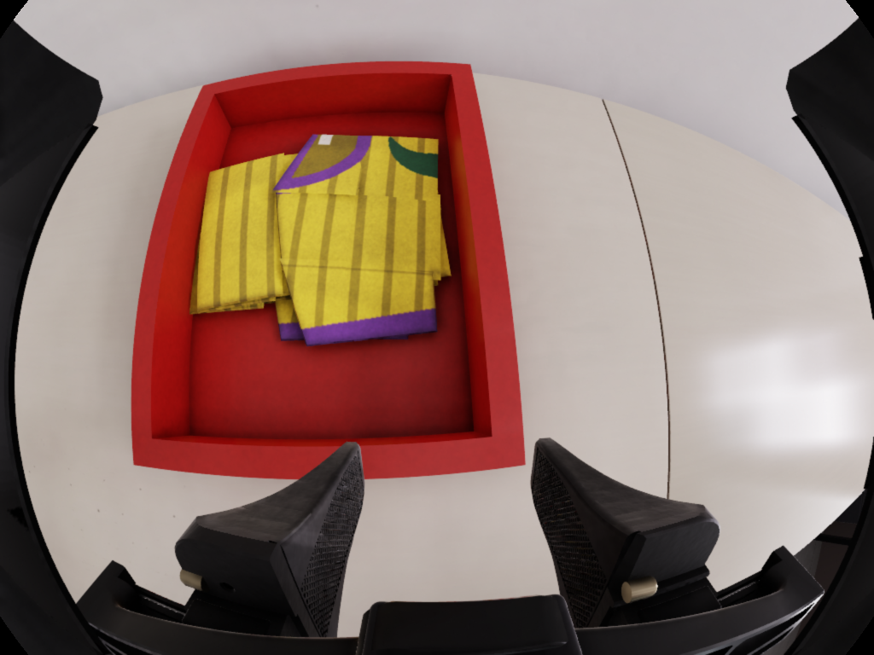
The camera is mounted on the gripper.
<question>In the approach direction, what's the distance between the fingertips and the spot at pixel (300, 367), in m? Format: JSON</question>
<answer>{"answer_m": 0.156}</answer>
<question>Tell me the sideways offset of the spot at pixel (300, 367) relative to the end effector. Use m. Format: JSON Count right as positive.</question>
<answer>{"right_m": -0.114}</answer>
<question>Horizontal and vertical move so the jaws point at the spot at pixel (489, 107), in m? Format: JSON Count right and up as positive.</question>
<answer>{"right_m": 0.057, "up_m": 0.243}</answer>
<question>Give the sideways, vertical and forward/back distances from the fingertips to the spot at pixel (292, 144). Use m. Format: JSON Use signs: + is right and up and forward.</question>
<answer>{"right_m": -0.156, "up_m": 0.187, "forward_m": 0.251}</answer>
